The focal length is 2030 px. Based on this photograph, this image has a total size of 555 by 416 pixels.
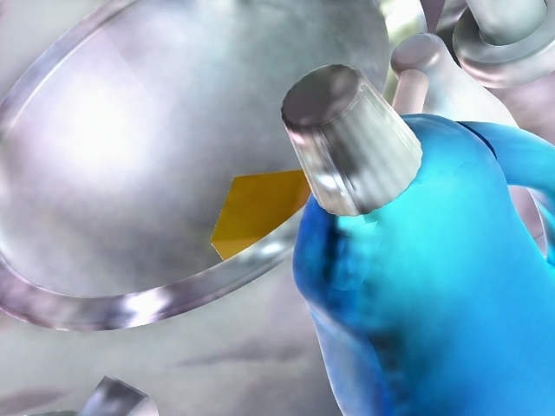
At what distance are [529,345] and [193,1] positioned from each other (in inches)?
11.18

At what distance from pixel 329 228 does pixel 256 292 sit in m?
0.151

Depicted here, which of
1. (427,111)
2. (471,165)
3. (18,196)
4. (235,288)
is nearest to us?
(471,165)

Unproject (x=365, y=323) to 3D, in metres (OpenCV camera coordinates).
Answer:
(0.018, 0.024, 0.425)

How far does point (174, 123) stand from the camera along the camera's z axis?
71.1 cm

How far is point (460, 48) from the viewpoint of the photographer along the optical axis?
567 mm

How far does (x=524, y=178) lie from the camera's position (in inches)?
17.26

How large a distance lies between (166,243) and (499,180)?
0.281m

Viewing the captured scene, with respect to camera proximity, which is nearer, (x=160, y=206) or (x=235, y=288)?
(x=235, y=288)

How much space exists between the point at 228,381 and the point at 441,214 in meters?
0.151

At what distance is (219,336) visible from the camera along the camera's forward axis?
569 millimetres

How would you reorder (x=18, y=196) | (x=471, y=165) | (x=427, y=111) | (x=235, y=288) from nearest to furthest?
(x=471, y=165) → (x=427, y=111) → (x=235, y=288) → (x=18, y=196)

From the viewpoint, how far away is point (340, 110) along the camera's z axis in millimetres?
406

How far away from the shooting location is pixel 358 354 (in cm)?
43.4

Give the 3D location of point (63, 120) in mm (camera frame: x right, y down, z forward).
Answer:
(-73, -30, 698)

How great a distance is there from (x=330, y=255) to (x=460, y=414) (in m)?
0.049

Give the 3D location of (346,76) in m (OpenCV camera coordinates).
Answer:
(0.014, -0.027, 0.412)

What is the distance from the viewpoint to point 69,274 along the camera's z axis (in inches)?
26.45

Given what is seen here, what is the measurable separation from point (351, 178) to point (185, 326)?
17.5 centimetres

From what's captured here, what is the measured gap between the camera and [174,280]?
685 millimetres

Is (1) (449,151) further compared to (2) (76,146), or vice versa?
(2) (76,146)

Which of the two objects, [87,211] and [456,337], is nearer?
[456,337]

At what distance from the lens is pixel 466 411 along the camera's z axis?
1.457ft
